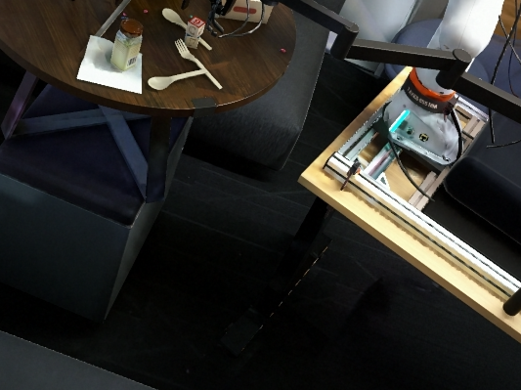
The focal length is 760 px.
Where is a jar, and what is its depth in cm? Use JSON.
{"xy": [124, 56], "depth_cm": 154.3}
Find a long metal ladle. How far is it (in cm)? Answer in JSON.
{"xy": [118, 12], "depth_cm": 163.9}
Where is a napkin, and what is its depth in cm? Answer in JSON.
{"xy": [89, 68], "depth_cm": 154.7}
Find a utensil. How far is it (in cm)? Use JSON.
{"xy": [165, 81], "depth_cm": 159.4}
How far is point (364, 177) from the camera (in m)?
1.787
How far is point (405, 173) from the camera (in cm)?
182.3
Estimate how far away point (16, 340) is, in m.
1.880
